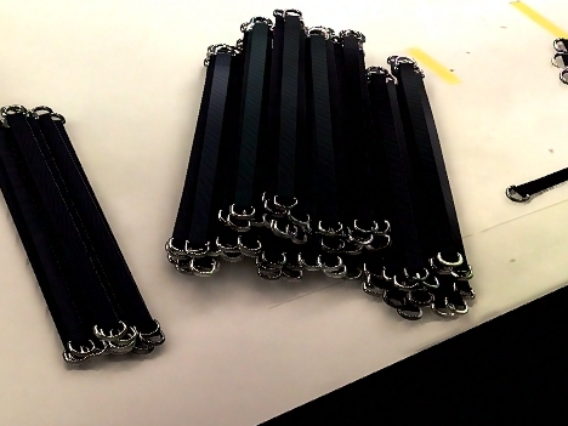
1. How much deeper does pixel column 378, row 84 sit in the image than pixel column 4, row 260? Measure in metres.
0.27m
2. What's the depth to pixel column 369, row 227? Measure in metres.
1.88m
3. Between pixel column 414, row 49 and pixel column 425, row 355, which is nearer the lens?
pixel column 425, row 355
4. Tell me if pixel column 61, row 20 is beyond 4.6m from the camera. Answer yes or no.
no
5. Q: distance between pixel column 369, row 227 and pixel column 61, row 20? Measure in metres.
0.50m
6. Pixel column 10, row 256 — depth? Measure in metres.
1.82m
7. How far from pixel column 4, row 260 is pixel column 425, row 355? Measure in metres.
0.40m
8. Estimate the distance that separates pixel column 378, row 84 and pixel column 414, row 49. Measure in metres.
0.14m
